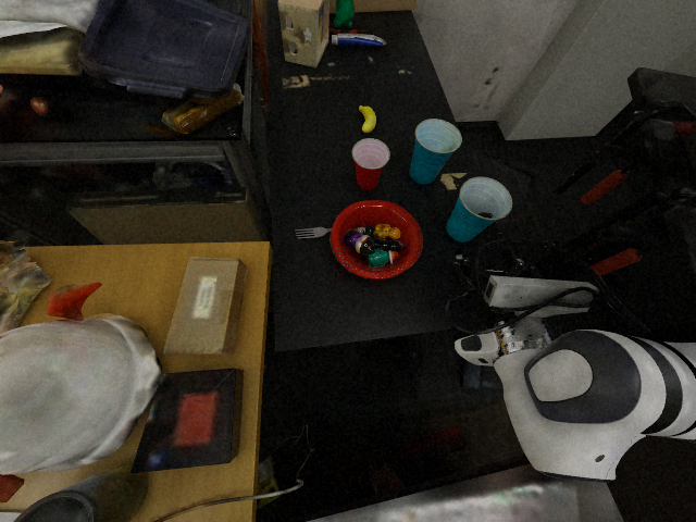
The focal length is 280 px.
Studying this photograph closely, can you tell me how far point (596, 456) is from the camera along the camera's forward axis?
275mm

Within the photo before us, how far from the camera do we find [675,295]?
1.400 meters

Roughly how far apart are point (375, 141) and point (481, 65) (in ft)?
4.337

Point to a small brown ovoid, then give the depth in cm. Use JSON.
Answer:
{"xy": [42, 107], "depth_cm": 56.0}

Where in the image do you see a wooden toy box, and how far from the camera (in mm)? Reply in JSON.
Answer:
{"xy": [303, 13], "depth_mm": 711}

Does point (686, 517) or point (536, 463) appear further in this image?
point (686, 517)

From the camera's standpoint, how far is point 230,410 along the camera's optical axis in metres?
0.393

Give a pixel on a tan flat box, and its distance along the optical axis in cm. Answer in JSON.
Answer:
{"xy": [208, 318], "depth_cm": 44.4}

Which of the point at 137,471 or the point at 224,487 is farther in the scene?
the point at 224,487

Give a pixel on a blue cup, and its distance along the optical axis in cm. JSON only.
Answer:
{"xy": [468, 224], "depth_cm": 54.4}

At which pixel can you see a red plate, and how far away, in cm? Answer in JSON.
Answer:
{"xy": [365, 209], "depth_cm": 58.2}

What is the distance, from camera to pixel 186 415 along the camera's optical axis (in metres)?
0.380

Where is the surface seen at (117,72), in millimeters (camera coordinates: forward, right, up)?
(494, -403, 331)

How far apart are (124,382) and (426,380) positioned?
3.520 feet

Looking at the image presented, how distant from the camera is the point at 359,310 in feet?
1.764

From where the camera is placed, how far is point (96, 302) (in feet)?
1.606

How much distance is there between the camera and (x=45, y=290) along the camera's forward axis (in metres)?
0.493

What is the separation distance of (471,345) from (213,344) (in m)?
0.389

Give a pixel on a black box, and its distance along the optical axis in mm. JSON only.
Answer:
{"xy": [178, 418], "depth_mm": 377}

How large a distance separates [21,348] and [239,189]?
0.515 m

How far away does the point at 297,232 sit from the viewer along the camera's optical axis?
600 mm

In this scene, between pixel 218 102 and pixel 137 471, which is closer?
pixel 137 471

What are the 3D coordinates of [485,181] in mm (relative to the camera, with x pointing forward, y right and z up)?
(542, 264, 153)
